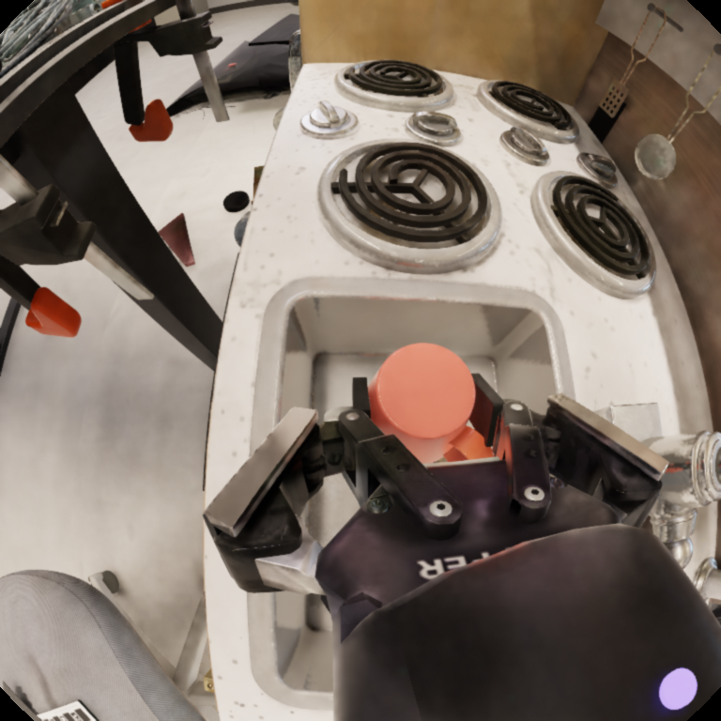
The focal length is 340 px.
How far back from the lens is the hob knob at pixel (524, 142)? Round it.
Approx. 24 centimeters.
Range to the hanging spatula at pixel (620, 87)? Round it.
Approx. 18 centimeters.
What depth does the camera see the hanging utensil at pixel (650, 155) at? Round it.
Approx. 17 centimeters.
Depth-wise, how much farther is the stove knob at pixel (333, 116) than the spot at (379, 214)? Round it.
Approx. 3 centimeters.
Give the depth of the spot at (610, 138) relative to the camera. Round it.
Approx. 27 centimeters.
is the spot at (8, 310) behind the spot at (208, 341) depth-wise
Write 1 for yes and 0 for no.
1
